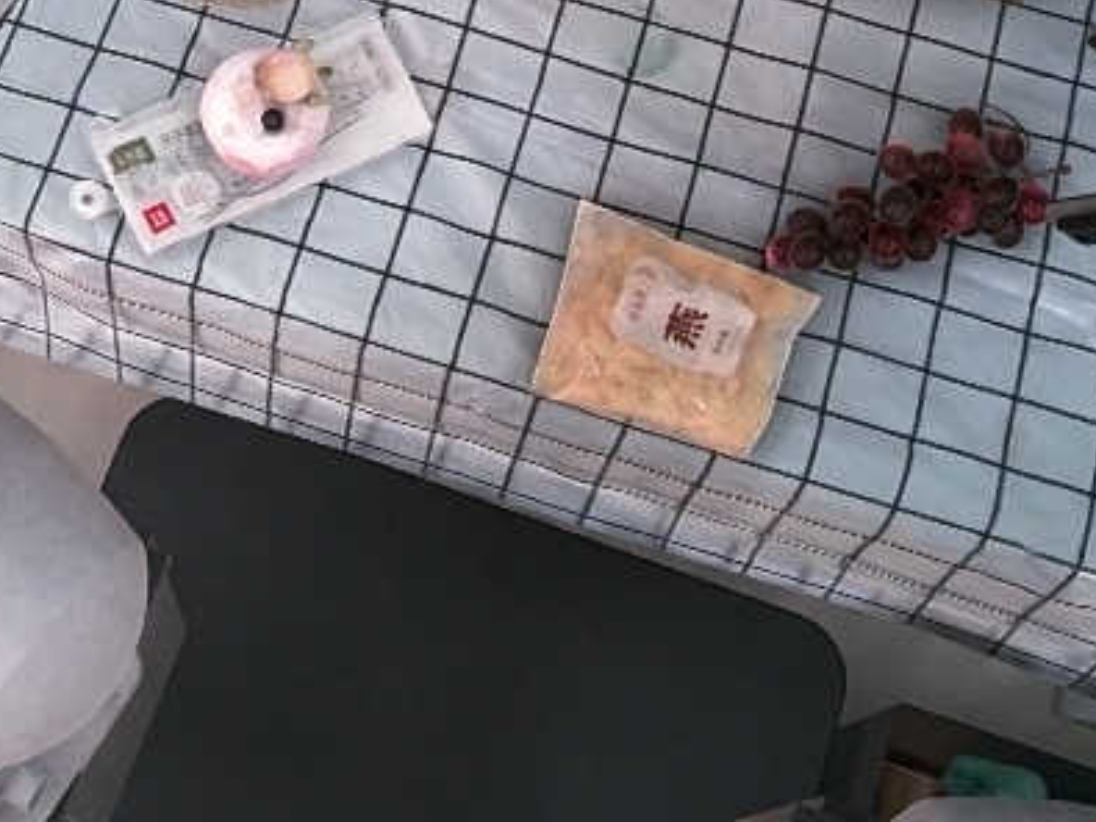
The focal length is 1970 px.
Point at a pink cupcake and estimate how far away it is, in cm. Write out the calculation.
Pixel: (253, 134)
Endpoints: (258, 47), (284, 174)
Size in pixels = sqrt((284 - 258)^2 + (174 - 47)^2) = 130 px
Real size: about 7.0 cm
Depth = focal length * real size / size in pixels = 1970 * 7.0 / 130 = 106.1 cm
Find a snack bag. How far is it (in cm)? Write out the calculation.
Pixel: (695, 329)
Endpoints: (557, 297), (779, 387)
Size in pixels = sqrt((779 - 557)^2 + (387 - 297)^2) = 240 px
Real size: about 12.3 cm
Depth = focal length * real size / size in pixels = 1970 * 12.3 / 240 = 101.0 cm
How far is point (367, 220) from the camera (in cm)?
107.2
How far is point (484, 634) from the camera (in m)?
1.54
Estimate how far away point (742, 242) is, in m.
1.07
